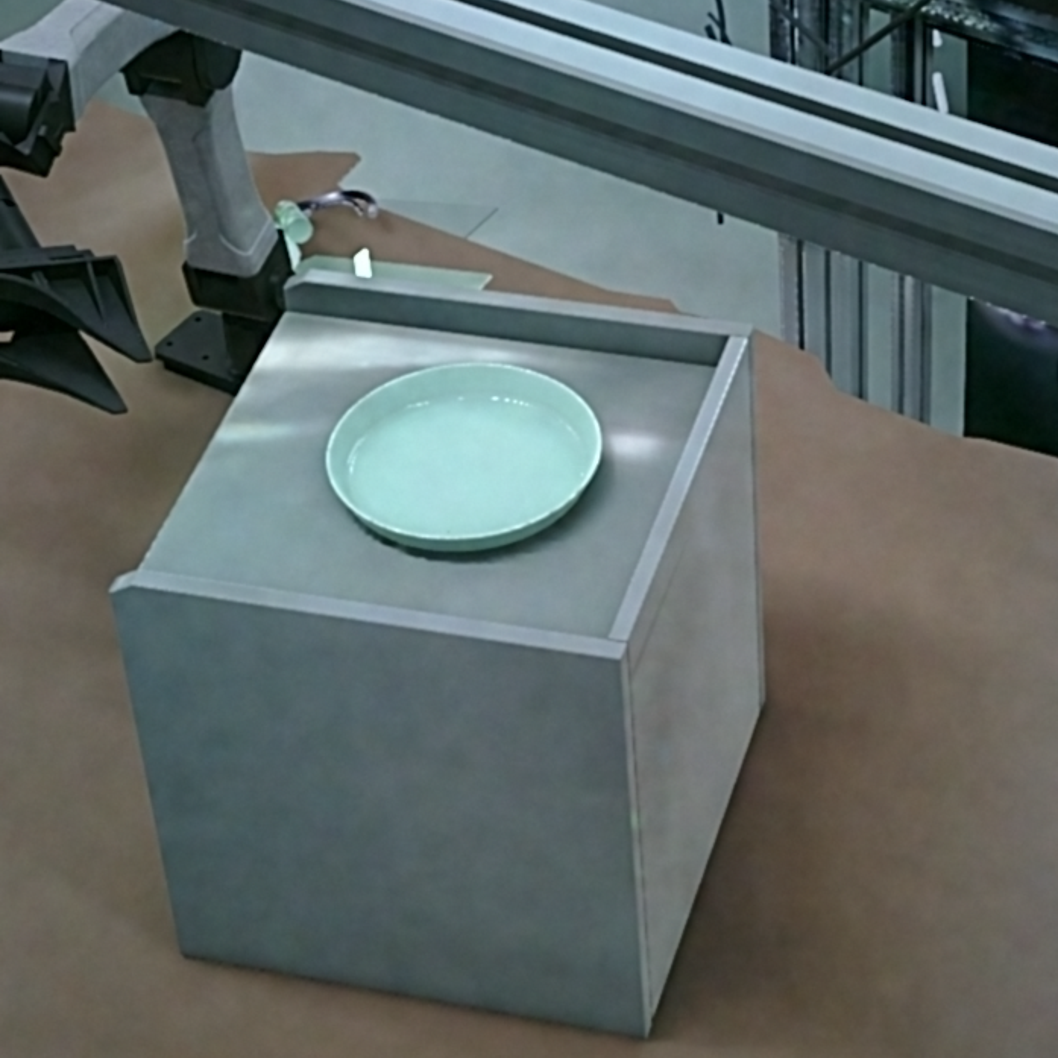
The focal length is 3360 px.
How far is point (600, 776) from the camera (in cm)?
215.5
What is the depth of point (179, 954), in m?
2.402
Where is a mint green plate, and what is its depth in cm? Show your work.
Pixel: (501, 454)
Endpoints: (326, 457), (599, 457)
Span in the image = 599 - 326 = 273 px
Real span ~ 18.4 cm
Depth = focal length * real span / span in the image = 3360 * 18.4 / 273 = 226.5 cm
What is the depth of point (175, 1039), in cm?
234.2
